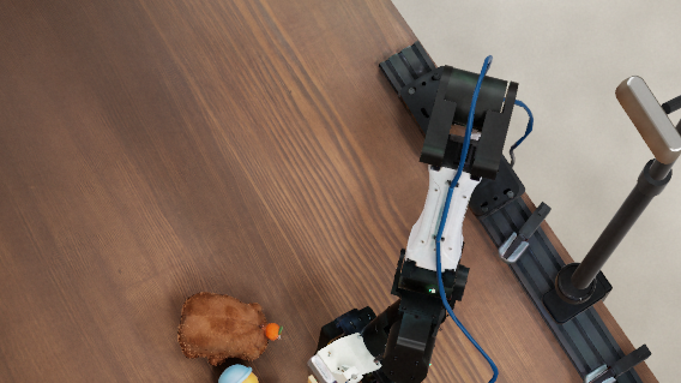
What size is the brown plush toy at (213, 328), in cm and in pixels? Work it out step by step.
Actual size ≈ 11.9 cm
Endpoints: (179, 322), (269, 339)
Size in pixels = √((269 - 179)² + (339 - 322)²) = 92 px
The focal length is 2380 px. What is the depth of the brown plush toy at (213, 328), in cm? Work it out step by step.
Distance = focal length × actual size / size in pixels = 2380 × 11.9 / 92 = 307.8 cm
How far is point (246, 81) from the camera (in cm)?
318.9
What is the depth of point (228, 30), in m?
3.207
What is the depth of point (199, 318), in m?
3.020
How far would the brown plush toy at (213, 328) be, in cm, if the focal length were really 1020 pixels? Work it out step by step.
Distance = focal length × actual size / size in pixels = 1020 × 11.9 / 92 = 131.9 cm
